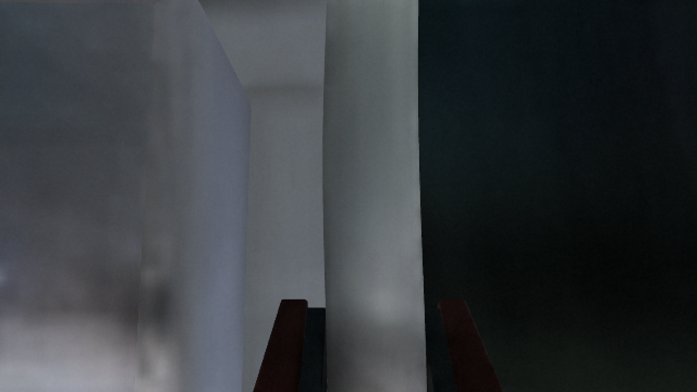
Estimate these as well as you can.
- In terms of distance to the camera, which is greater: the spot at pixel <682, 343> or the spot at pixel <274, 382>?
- The spot at pixel <682, 343>.
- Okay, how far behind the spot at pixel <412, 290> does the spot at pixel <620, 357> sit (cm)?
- About 10.4 cm.
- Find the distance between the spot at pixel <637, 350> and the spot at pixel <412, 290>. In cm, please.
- About 12.9 cm.
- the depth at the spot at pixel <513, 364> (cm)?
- About 22.8 cm.
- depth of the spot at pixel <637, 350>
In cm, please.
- About 22.8 cm.
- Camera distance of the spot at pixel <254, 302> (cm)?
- About 21.5 cm.
